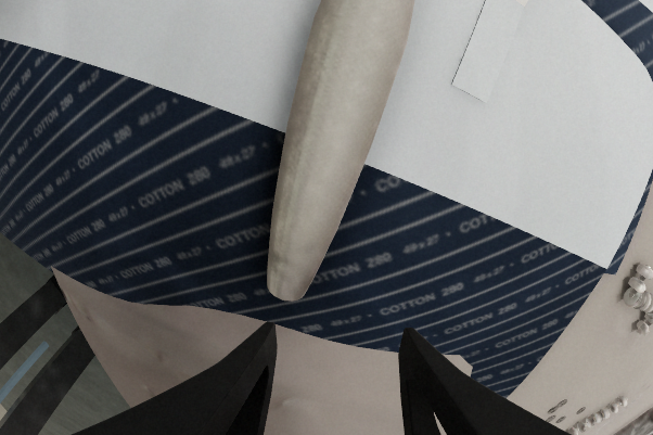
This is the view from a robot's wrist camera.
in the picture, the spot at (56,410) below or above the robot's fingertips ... below
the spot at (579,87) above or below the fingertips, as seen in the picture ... above
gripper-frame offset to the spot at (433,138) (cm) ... right: 3.7, up: 6.1, forward: 4.4
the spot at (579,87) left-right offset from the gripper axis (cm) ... right: 11.0
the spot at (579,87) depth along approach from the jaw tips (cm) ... 4.4
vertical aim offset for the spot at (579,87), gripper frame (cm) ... up: 8.9
